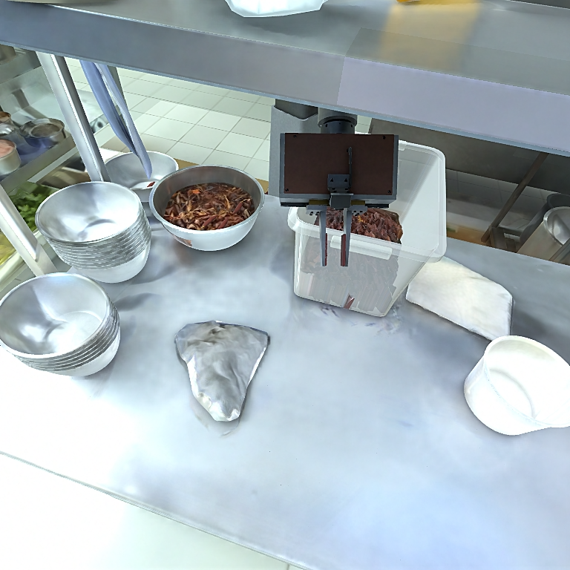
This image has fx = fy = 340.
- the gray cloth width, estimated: 5.2in
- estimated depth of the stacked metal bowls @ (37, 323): 20.7in
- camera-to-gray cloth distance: 22.2in
